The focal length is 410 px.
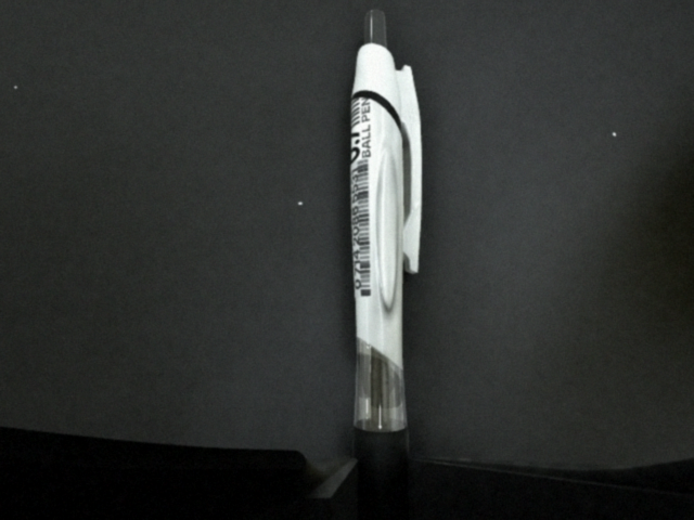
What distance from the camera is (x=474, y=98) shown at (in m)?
0.093

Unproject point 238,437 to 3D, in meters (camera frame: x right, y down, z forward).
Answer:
(-0.022, 0.036, 0.084)

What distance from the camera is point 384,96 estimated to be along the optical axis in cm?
8.1

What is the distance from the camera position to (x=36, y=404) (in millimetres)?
84

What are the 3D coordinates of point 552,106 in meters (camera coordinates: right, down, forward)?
(0.046, -0.035, 0.093)

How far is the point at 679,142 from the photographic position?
9.2 cm

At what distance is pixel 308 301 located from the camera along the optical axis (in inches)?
3.44

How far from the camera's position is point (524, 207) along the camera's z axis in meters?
0.090

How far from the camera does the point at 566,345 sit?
0.284 feet

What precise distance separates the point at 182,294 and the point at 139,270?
0.035ft

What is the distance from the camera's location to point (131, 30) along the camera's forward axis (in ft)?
0.311

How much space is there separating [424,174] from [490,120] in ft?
0.065

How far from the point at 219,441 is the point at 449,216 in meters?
0.067

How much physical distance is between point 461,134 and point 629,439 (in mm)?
73
